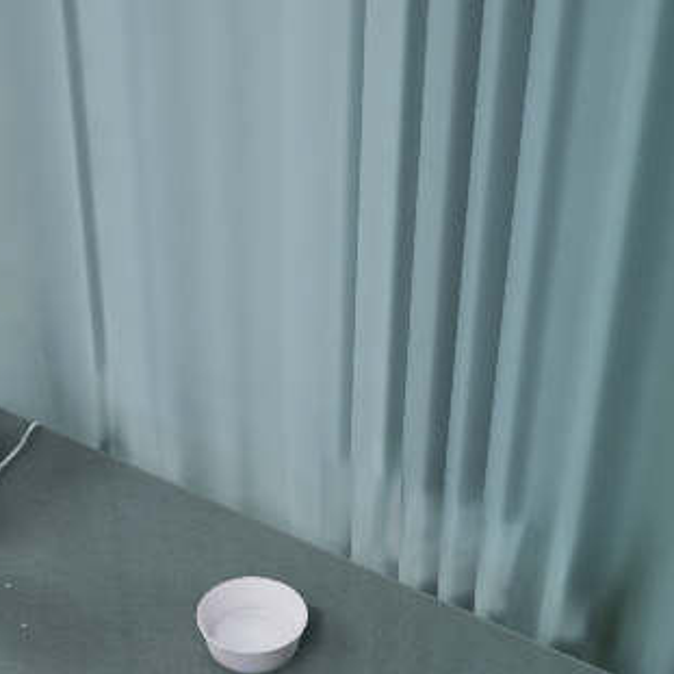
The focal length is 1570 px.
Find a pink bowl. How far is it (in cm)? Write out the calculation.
Position in the image: (271, 625)
Opposite edges: (199, 625), (305, 625)
Span in pixels = 305 − 199 = 106 px
Physical span ≈ 11.9 cm
Distance = focal length × physical span / span in pixels = 1570 × 11.9 / 106 = 176.3 cm
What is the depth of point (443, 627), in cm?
177.1
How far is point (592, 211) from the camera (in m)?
1.456
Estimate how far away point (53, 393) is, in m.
2.151
